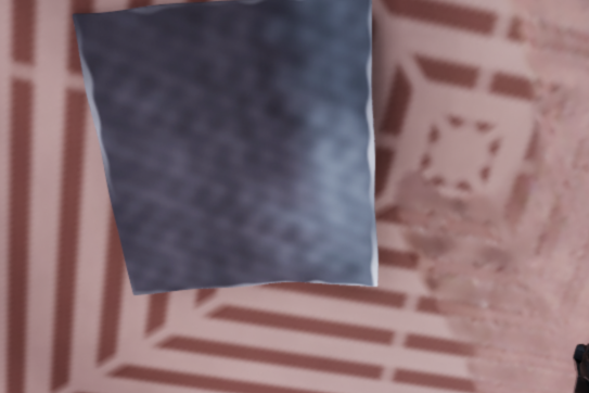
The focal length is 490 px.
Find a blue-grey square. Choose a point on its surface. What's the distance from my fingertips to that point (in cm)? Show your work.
Where the fingertips would meet: pixel (278, 386), depth ≈ 7.8 cm
Blue-grey square: pixel (289, 92), depth ≈ 11.8 cm
Ahead = object depth − fingertip depth = 11.8 − 7.8 = 4.0 cm
Right of the fingertips ≈ 0.2 cm
Down from the fingertips ≈ -5.3 cm
Straight-line distance = √(ahead² + right² + down²) = √(4.0² + 0.2² + (-5.3)²) = 6.6 cm
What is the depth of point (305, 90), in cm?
11.7
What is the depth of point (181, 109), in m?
0.120
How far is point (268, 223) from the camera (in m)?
0.130
